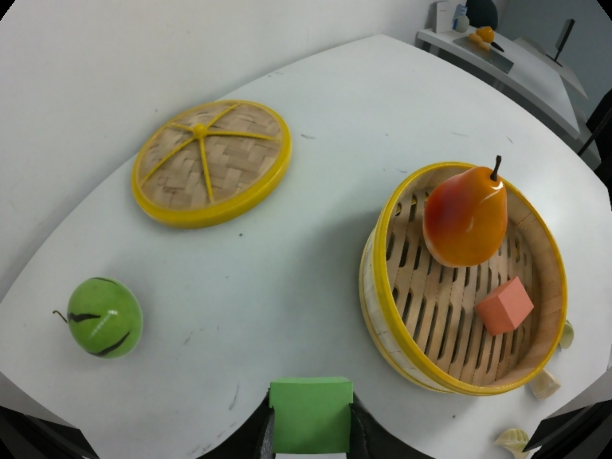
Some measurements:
Query: What's the distance from my viewpoint to the green toy watermelon near 107,333 (centimeters)? Digits only.
Result: 14.3
Query: In terms of depth, which comes first from the camera: the dark grey slab near 506,68 or the green cube near 316,417?
Result: green cube
Query: What's the depth of the orange cube near 511,295 in this frame (centimeters)? Digits only.
Result: 15.9
Query: For the bamboo steamer lid near 201,166 and the orange pear near 477,213, which is farther from the camera?
Result: bamboo steamer lid
